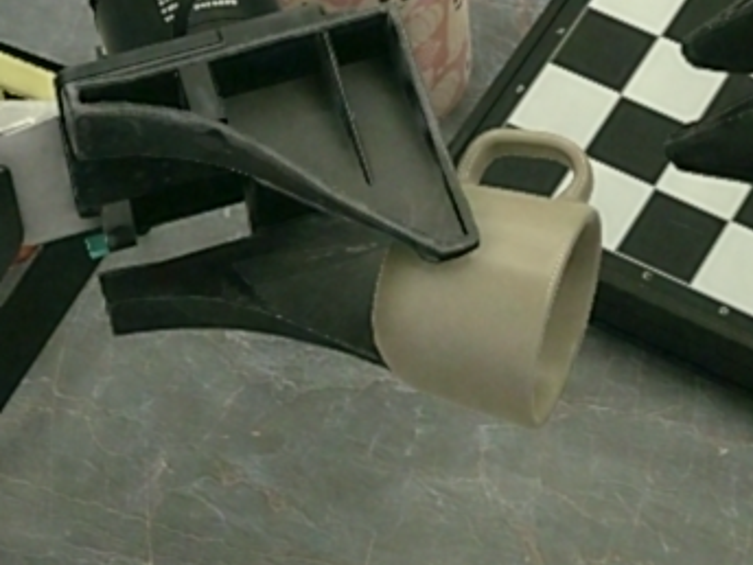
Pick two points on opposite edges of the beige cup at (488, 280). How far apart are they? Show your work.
Actual span ≈ 8.5 cm
Edge pixels: (448, 402), (539, 131)
Apparent span = sqrt((539 - 448)^2 + (402 - 131)^2) = 286 px
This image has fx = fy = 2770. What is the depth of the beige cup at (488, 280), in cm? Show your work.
Distance = focal length * actual span / apparent span = 2770 * 8.5 / 286 = 82.3 cm
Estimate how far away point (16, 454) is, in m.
1.12
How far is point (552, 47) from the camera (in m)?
1.21
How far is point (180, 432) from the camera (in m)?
1.13
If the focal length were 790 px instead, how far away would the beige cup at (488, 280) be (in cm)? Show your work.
Distance = focal length * actual span / apparent span = 790 * 8.5 / 286 = 23.5 cm
